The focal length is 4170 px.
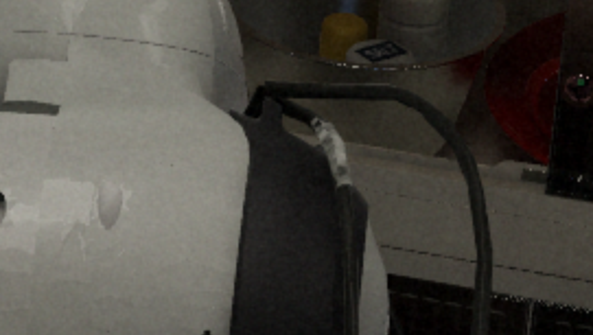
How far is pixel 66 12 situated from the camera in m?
1.342

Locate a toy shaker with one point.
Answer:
(403, 7)

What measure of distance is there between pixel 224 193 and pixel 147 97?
6.6cm

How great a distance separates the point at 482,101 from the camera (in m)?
2.296

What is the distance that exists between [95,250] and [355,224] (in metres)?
0.084

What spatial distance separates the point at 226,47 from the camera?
4.563ft

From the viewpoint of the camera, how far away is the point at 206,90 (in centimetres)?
136.4

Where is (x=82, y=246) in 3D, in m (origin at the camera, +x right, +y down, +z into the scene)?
(-0.065, 0.024, 1.270)

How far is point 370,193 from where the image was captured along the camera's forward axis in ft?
7.030

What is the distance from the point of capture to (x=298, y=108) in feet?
4.363

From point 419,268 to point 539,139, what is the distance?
124 millimetres

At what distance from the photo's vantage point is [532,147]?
2.177m

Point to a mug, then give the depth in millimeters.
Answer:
(548, 73), 2175 millimeters

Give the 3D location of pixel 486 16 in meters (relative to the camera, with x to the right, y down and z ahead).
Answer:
(0.102, -0.081, 2.234)

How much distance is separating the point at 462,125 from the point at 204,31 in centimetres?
91.2

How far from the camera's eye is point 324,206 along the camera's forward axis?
1.289 metres

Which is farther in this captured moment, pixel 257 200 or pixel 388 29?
pixel 388 29
